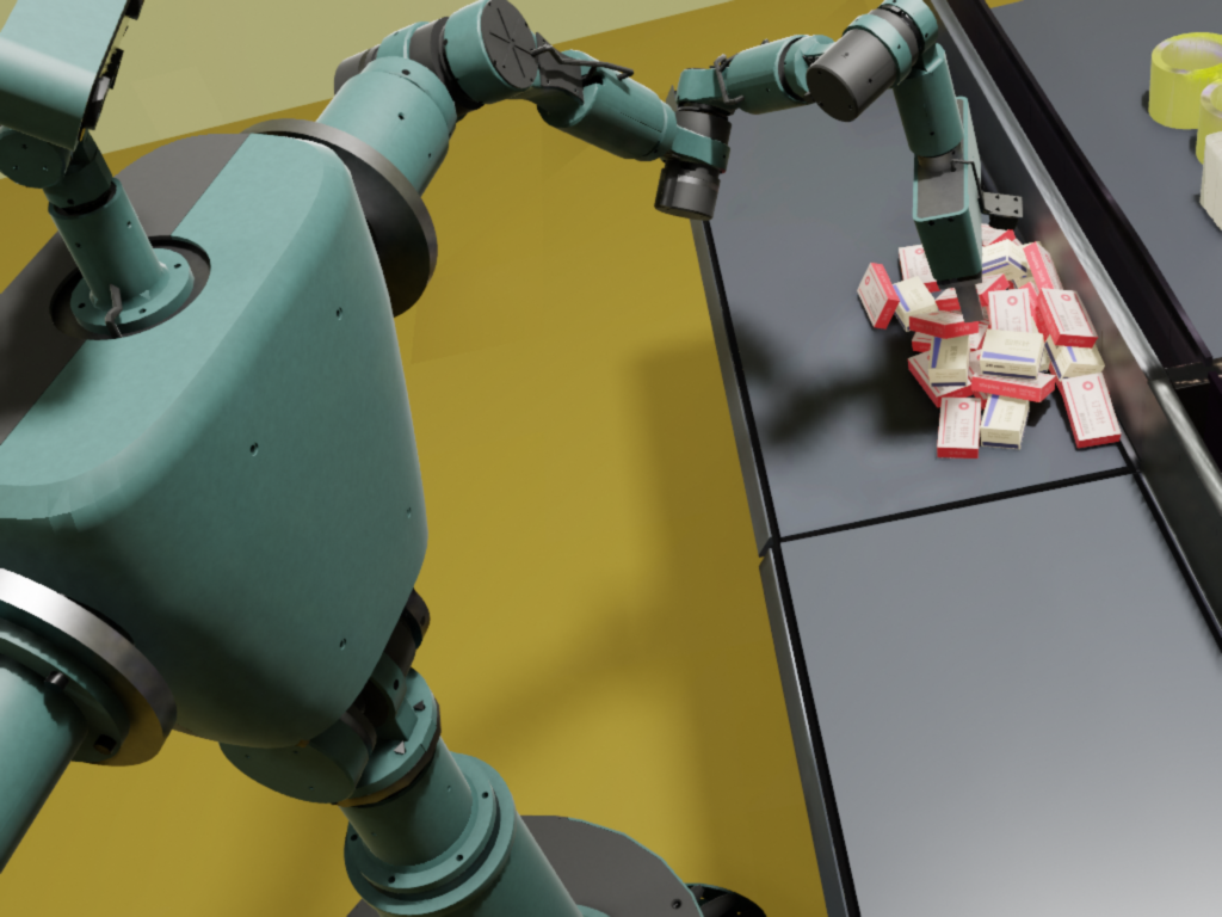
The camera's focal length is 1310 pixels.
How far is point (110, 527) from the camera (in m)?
0.64
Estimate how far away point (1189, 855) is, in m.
0.94
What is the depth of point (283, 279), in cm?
73.5
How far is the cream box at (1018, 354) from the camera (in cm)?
120.1
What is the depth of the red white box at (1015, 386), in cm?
121.5
